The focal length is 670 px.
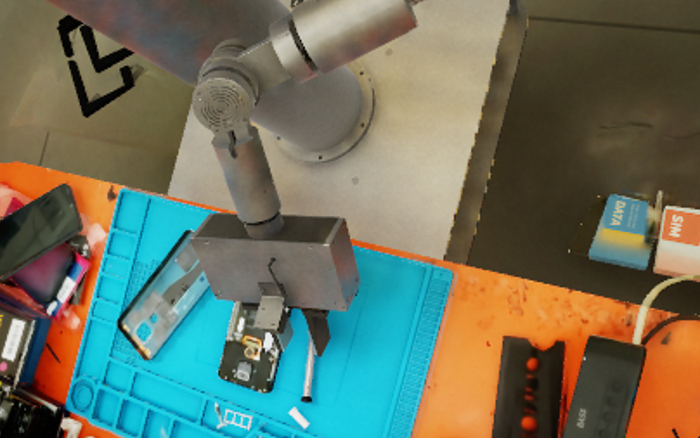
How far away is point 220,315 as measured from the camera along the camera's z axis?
2.655 ft

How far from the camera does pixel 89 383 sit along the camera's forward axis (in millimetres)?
867

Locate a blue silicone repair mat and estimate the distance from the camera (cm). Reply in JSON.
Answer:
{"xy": [387, 393], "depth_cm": 71.8}

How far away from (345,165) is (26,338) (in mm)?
543

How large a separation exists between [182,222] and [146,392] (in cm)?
21.9

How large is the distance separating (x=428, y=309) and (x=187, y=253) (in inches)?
12.59

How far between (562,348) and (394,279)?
7.44 inches

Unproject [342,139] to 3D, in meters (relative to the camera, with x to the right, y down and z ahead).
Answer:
(-0.013, -0.130, 1.100)

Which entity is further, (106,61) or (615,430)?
(106,61)

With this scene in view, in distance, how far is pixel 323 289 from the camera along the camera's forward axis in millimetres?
640

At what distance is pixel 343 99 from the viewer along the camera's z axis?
3.397ft

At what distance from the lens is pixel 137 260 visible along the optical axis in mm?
868

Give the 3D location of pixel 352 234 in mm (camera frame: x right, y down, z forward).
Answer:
(4, 26, 1087)

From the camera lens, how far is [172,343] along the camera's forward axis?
0.83 metres

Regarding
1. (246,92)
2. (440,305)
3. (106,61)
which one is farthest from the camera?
(106,61)

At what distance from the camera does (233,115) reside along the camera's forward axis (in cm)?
57.0

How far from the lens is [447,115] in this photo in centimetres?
106.0

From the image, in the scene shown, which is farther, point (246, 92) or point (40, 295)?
point (40, 295)
